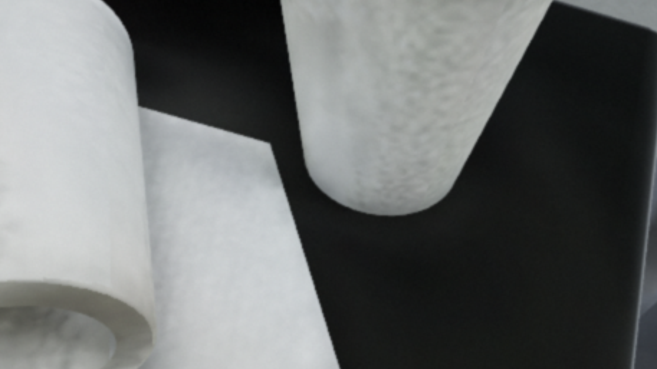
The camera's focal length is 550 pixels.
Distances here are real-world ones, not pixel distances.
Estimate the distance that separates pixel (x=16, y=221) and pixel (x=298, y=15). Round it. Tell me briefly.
Roughly 3 inches.
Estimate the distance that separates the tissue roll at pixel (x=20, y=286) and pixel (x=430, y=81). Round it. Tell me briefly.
Roughly 4 inches.
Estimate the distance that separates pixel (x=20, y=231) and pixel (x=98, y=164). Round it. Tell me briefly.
Roughly 1 inch.
